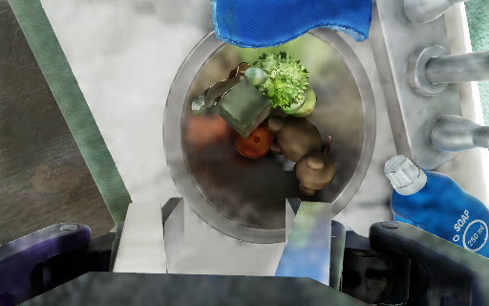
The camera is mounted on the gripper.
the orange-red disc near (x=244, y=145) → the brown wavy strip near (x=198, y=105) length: 5.6 cm
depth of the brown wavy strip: 26.1 cm
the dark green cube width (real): 3.7 cm
